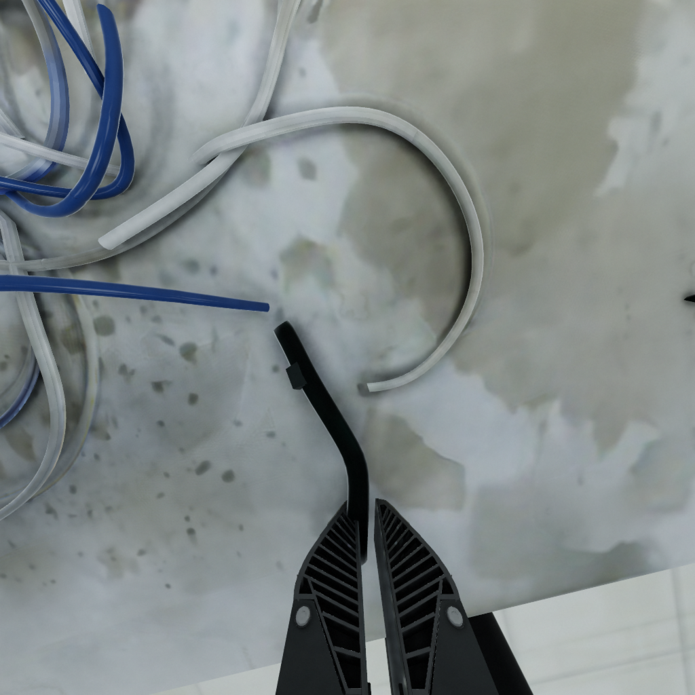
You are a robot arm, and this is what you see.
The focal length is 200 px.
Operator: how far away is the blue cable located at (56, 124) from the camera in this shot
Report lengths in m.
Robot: 0.093
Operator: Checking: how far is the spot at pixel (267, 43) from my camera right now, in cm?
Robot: 10.1
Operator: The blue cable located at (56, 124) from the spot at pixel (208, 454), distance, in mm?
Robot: 177
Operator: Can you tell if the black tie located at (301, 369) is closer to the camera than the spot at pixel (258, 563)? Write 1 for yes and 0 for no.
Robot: 1
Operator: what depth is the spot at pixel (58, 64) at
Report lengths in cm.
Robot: 8.6
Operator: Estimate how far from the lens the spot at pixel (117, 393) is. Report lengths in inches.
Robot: 4.8
